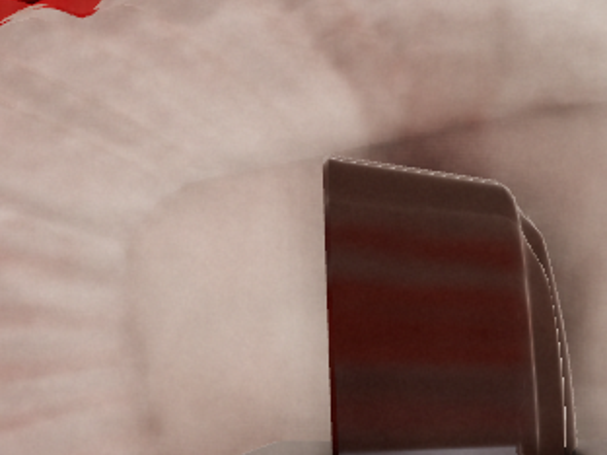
Prompt: How far does the camera sit from point (436, 203)?
A) 19.2 cm
B) 8.8 cm
Response: B

Prompt: Estimate depth: point (12, 111).
A) 10.2 cm
B) 5.7 cm
Response: A

Prompt: Does point (590, 226) appear closer to the camera than point (520, 422) in this picture?
A) Yes
B) No
Response: B

Prompt: Distance of point (39, 144) from the lens?
A) 5.4 cm
B) 20.7 cm
C) 2.7 cm
D) 10.5 cm
Response: D

Prompt: Determine whether point (454, 125) is located at a distance greater than 20 cm from the camera.
A) Yes
B) No
Response: B

Prompt: What's the distance to point (444, 193) from the camera position?
A) 8.9 cm
B) 15.9 cm
Response: A

Prompt: How distant is point (520, 422) from point (436, 203)? I need it in centimetres.
Response: 1.4 cm

Prompt: Distance between point (590, 226) and point (444, 193) please
A) 0.6 cm
B) 2.3 cm
C) 1.2 cm
Response: B

